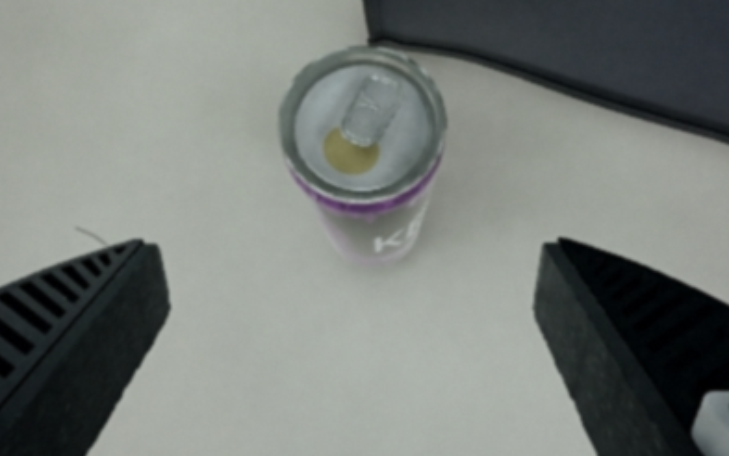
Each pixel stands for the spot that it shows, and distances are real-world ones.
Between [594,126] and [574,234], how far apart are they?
0.07 meters

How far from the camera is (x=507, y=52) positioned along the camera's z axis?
296mm

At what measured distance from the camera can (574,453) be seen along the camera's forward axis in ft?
0.90

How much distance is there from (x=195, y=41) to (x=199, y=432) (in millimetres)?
253

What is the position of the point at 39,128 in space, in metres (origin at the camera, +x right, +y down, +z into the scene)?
(-0.216, -0.066, 0.329)

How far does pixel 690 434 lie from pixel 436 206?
24.0cm

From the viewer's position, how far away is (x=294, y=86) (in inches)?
6.30

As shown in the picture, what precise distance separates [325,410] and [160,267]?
0.612 ft

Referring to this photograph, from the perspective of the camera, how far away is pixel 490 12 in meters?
0.26

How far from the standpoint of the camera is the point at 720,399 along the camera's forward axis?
66 mm

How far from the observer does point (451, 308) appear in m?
0.29

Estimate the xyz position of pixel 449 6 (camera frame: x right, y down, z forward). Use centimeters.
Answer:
(4.6, -12.0, 26.0)

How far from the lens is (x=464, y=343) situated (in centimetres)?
28.8

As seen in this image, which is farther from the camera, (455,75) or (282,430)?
(455,75)

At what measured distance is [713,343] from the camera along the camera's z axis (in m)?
0.09

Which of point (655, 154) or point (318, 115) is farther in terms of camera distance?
point (655, 154)

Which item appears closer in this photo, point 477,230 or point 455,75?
point 477,230
